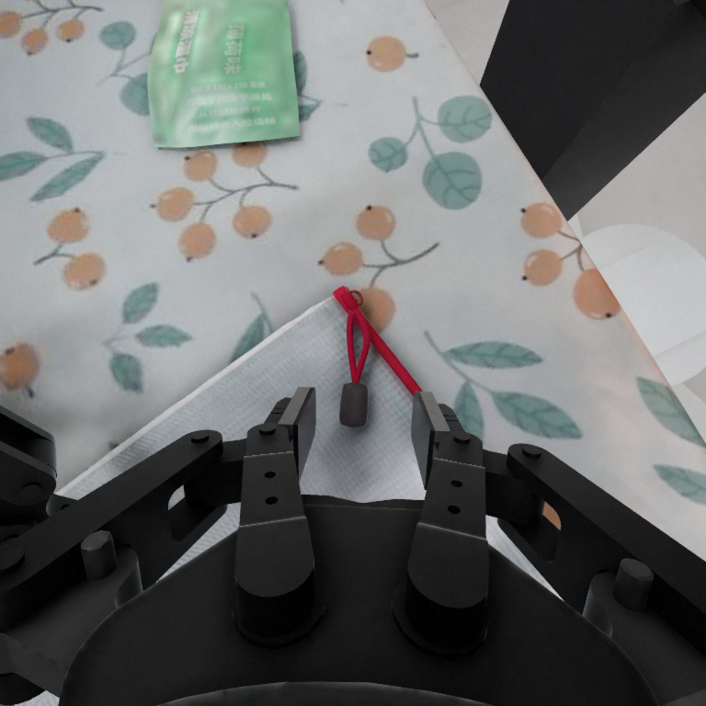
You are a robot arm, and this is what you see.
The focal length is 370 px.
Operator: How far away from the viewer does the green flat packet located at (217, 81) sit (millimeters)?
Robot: Somewhere near 210 mm.
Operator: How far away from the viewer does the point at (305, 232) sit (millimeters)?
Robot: Somewhere near 204 mm.
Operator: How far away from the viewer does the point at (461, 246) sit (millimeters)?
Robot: Somewhere near 199 mm.
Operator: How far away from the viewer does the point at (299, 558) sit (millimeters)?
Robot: Somewhere near 59 mm.
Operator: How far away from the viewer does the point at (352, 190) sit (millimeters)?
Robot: Somewhere near 206 mm.
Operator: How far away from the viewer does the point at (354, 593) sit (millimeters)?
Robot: Somewhere near 62 mm.
